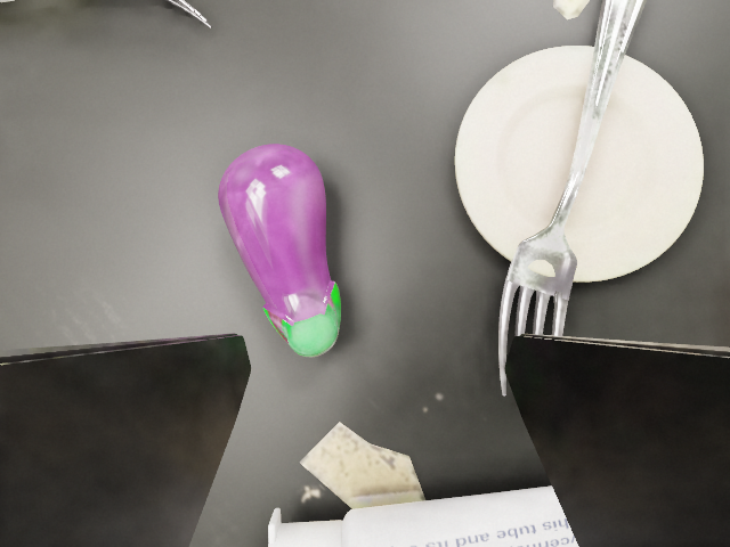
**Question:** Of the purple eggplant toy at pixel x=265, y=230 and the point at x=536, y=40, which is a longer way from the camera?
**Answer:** point at x=536, y=40

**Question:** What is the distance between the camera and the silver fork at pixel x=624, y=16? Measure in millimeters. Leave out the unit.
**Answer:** 156

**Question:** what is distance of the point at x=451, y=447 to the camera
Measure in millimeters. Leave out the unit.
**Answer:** 154

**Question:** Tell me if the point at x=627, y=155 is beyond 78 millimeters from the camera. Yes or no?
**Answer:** Yes

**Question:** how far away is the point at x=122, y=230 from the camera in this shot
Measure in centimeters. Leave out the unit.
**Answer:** 16.8

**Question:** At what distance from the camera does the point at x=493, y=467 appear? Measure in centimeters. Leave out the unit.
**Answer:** 15.3

